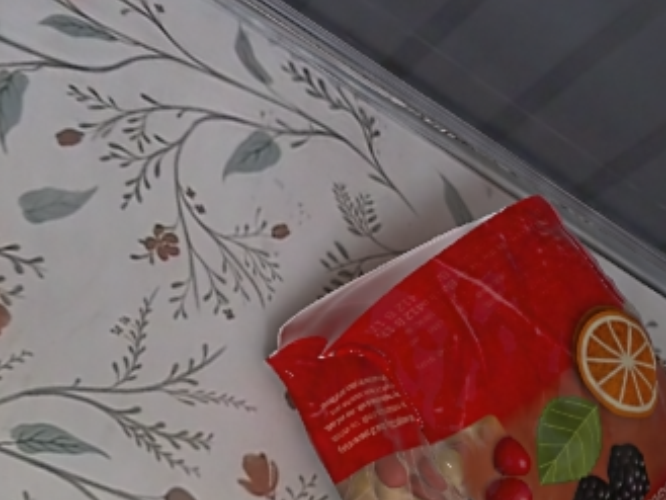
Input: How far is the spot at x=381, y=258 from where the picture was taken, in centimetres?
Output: Around 49.8 cm.
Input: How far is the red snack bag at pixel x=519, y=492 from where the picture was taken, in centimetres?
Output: Around 40.1 cm.
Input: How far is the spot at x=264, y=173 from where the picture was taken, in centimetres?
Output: Around 48.2 cm.
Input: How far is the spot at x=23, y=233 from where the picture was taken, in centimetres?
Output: Around 40.8 cm.
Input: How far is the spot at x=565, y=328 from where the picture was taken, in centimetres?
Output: Around 44.4 cm.
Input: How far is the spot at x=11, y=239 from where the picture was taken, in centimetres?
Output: Around 40.4 cm.
